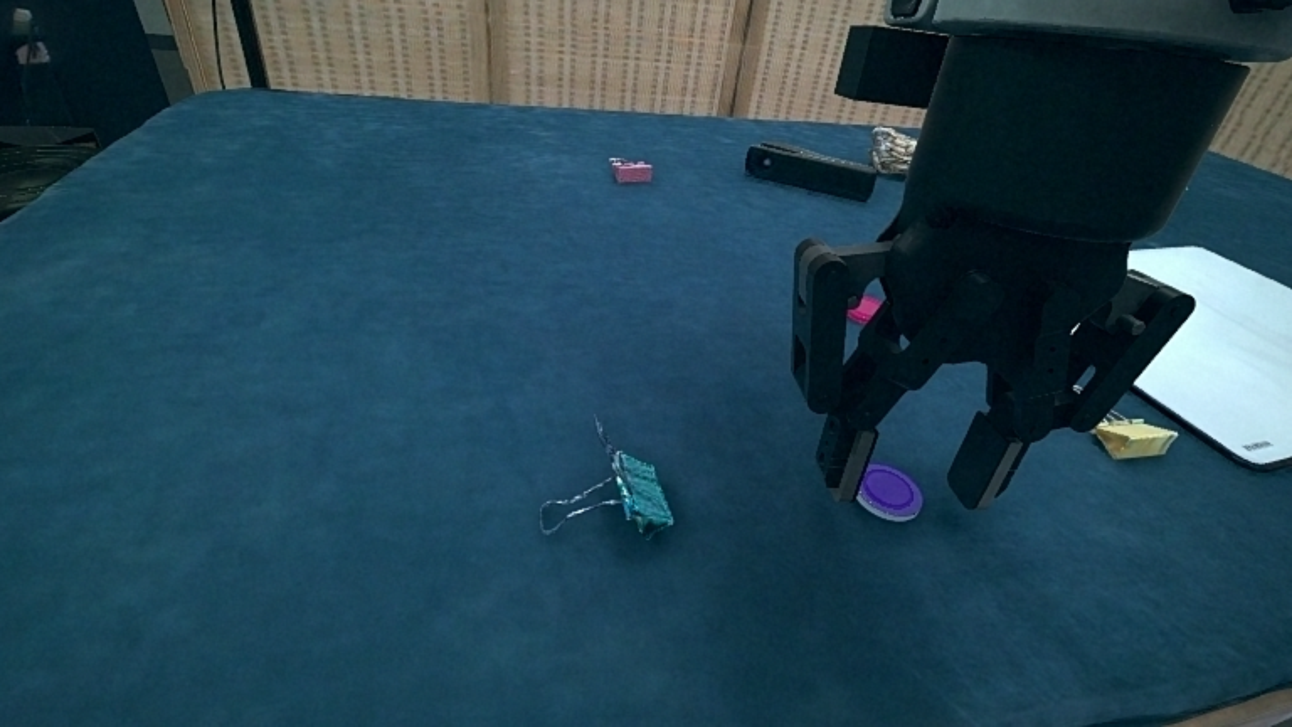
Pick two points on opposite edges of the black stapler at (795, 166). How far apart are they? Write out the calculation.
Actual size ≈ 12.3 cm
Edges: (746, 155), (874, 184)
Size in pixels = √((874 - 746)² + (184 - 155)²) = 131 px
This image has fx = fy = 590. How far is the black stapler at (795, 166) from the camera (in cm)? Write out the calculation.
Depth = focal length × actual size / size in pixels = 590 × 12.3 / 131 = 55.4 cm
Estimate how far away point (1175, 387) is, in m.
0.362
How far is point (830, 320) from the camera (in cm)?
20.0
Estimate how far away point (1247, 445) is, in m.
0.324
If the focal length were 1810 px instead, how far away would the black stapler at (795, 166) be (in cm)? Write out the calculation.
Depth = focal length × actual size / size in pixels = 1810 × 12.3 / 131 = 169.9 cm
